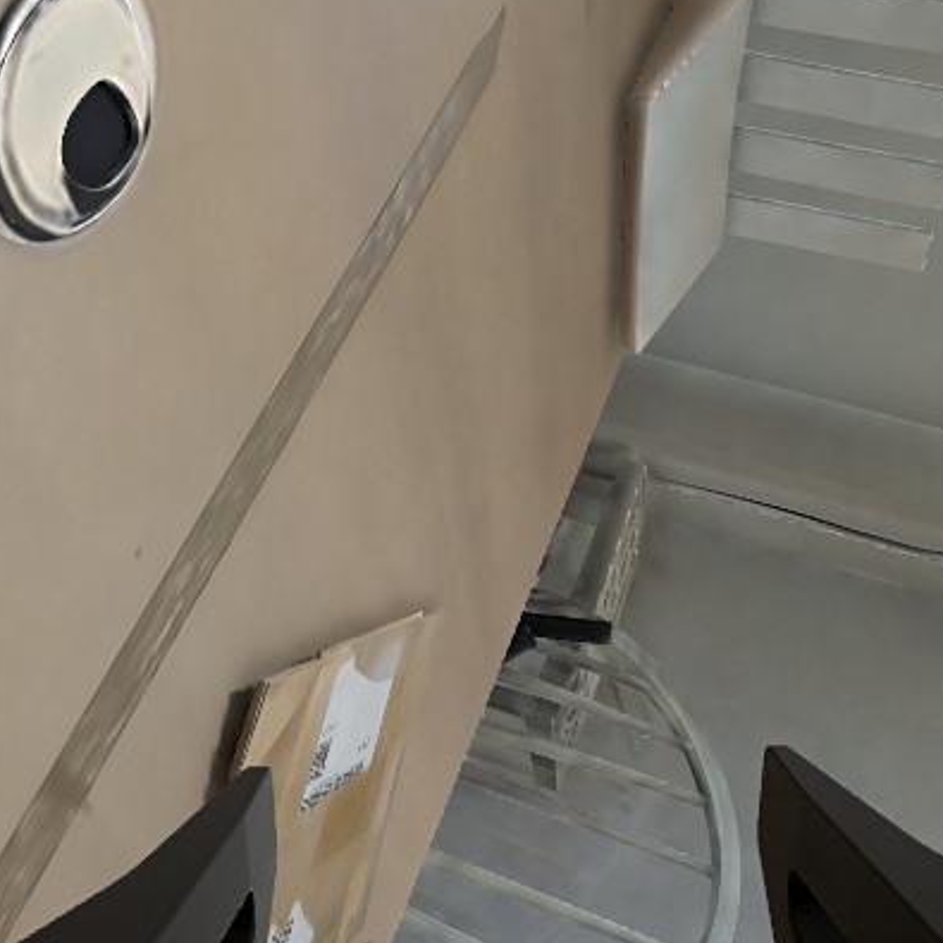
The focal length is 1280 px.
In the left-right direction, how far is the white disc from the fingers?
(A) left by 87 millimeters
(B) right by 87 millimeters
A
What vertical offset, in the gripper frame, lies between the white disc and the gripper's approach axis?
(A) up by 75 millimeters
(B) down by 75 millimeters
A
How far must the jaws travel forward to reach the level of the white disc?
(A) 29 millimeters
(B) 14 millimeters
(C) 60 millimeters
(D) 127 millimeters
D
